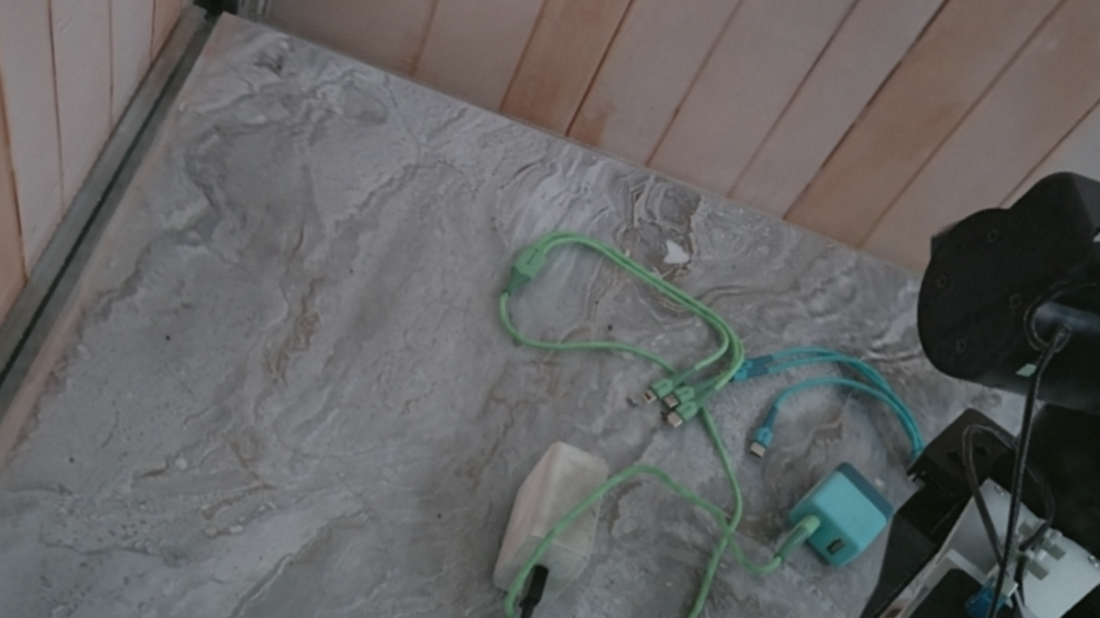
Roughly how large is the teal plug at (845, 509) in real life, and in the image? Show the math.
Actual span ≈ 5.0 cm
Edges: (811, 544), (871, 485)
Span in pixels = √((871 − 811)² + (544 − 485)²) = 84 px
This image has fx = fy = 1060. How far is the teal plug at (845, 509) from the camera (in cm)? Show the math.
Depth = focal length × actual span ÷ span in pixels = 1060 × 5.0 ÷ 84 = 63.1 cm
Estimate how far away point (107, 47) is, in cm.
56.6
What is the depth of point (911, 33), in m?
0.709
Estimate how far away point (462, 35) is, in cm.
74.7
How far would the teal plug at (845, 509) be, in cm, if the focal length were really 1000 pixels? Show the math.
Depth = focal length × actual span ÷ span in pixels = 1000 × 5.0 ÷ 84 = 59.5 cm
